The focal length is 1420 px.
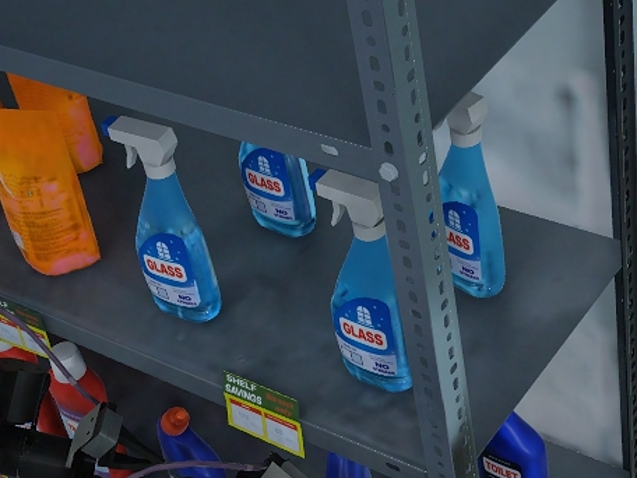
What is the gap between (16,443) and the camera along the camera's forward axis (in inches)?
61.41

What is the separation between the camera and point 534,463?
65.77 inches

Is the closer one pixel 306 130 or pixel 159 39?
pixel 306 130

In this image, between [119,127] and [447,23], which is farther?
[119,127]

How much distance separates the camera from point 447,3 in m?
1.253

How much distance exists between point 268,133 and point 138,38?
0.660 feet

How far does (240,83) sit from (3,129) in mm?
472

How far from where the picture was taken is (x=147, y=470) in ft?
4.650

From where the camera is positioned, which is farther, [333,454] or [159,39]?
[333,454]

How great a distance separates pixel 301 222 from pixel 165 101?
0.429 metres

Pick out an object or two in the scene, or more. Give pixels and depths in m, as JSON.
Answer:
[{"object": "clear blue spray bottle", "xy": [193, 283], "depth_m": 1.518}]

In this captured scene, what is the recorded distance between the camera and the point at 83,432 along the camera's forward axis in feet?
5.064

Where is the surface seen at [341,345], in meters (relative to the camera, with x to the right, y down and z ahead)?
(0.023, 0.108, 1.434)

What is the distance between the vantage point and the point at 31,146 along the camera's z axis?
1.580 meters

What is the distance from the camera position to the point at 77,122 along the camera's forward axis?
178.3 cm

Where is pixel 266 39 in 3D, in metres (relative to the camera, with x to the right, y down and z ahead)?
(-0.046, -0.176, 1.257)

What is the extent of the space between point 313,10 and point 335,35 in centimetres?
5.2

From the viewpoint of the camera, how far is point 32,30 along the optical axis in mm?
1343
